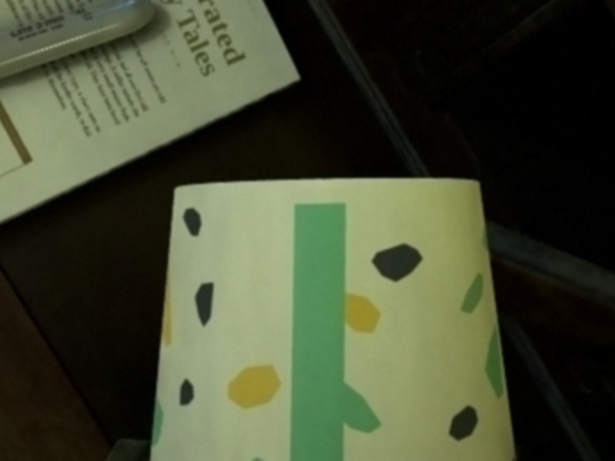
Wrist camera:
pixel (163, 444) depth estimate = 15 centimeters.
the grey marker near (32, 42) depth estimate = 42 centimeters.
pixel (54, 163) depth estimate = 44 centimeters.
the wooden cabinet door near (598, 313) depth estimate = 30 centimeters.
pixel (453, 277) depth estimate = 14 centimeters.
pixel (347, 257) depth estimate = 14 centimeters.
farther target (pixel (139, 171), pixel (276, 308)) = Pixel (139, 171).
depth of pixel (6, 34) = 42 centimeters.
